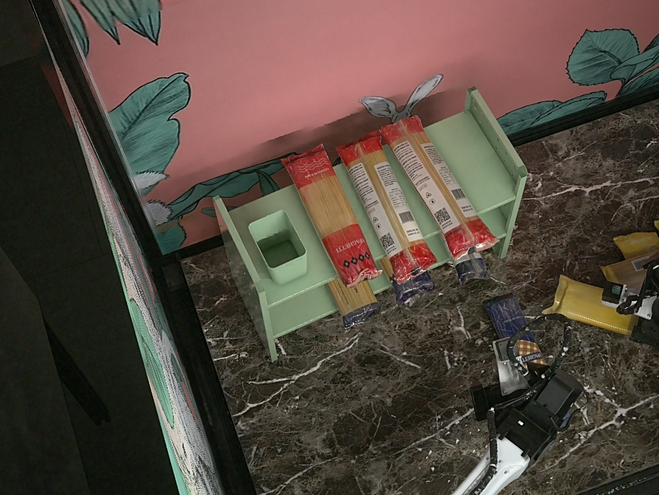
Question: How much distance separates the camera from the spot at pixel (x=287, y=374)?
Answer: ~227 centimetres

Question: Length of the straight line joining the spot at pixel (x=3, y=332) and the red ended pasta bag @ (x=304, y=170)?
Answer: ~58 centimetres

Question: How far back from the lens is the red ended pasta bag @ (x=304, y=170)?
Answer: ~210 centimetres

Question: distance from camera to the green container @ (x=267, y=231)?
Answer: ~204 centimetres

Question: Distance of the spot at pixel (x=261, y=286) from the lens?
Answer: ~205 centimetres

